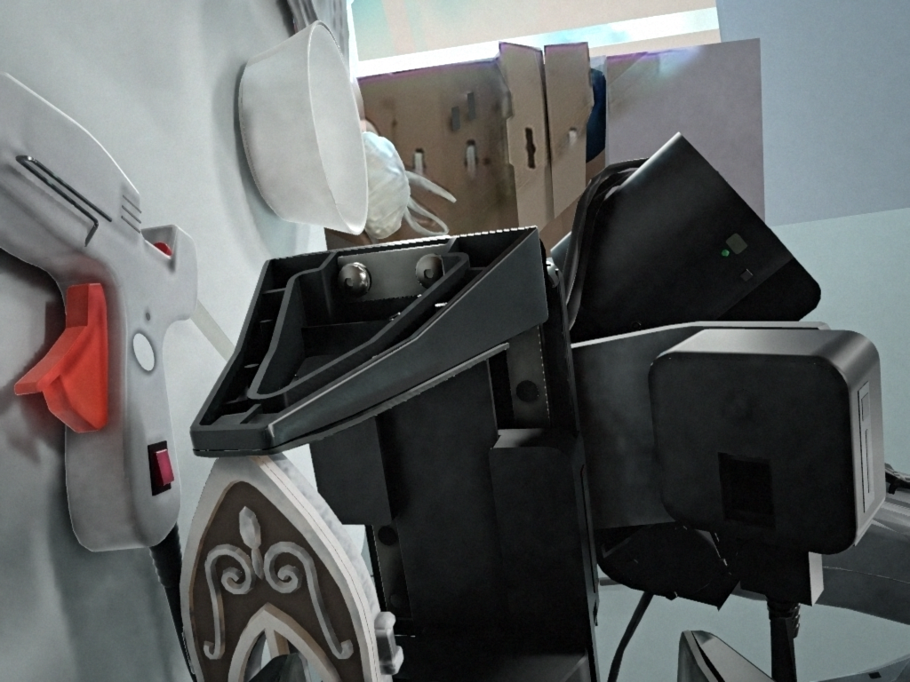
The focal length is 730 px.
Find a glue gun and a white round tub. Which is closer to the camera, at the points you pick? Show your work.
Glue gun: pixel (112, 350), depth ≈ 22.5 cm
White round tub: pixel (282, 101), depth ≈ 38.1 cm
Depths: 22.5 < 38.1
Closer: glue gun
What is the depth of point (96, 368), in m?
0.218
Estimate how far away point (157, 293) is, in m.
0.247
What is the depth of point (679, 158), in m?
0.231
